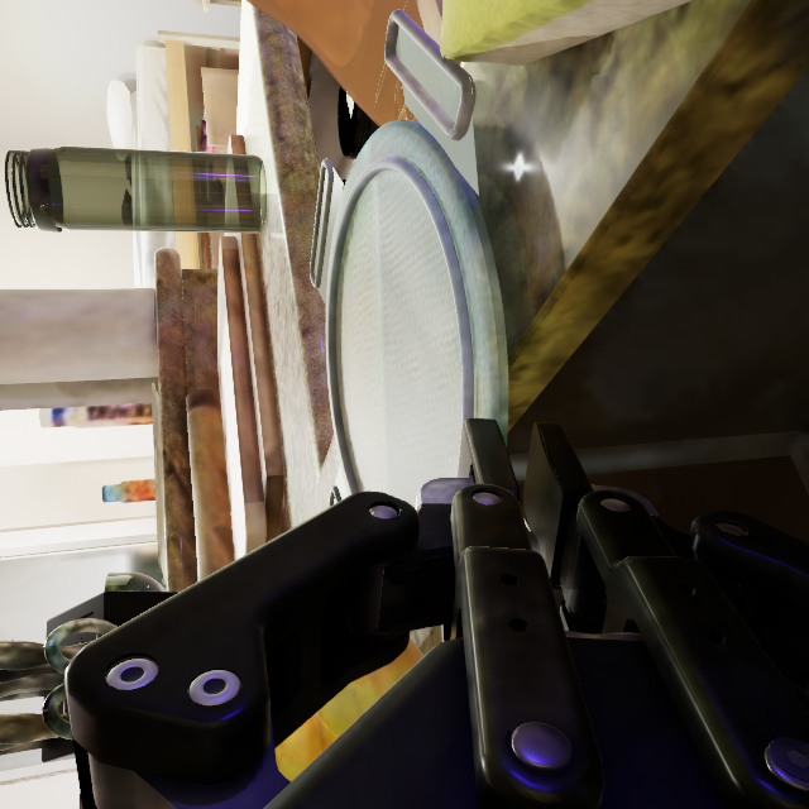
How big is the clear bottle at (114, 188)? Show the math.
Actual size ≈ 20.4 cm
Endpoints: (6, 188), (266, 188)
Apparent size = 266 − 6 = 260 px
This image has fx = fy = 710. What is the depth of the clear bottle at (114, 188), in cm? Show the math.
Depth = focal length × actual size ÷ apparent size = 710 × 20.4 ÷ 260 = 55.7 cm
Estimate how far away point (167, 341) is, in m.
0.998
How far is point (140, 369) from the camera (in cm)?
104.3
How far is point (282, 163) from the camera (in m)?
0.570
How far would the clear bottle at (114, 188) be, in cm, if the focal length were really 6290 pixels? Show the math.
Depth = focal length × actual size ÷ apparent size = 6290 × 20.4 ÷ 260 = 493.5 cm
